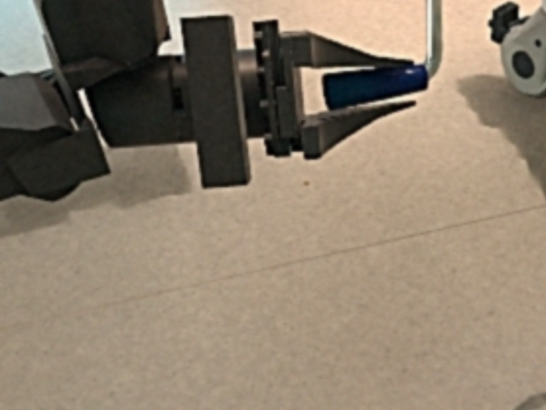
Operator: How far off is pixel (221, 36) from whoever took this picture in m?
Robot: 0.461
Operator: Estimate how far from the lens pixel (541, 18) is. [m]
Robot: 1.031
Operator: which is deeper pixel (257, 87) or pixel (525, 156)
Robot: pixel (525, 156)
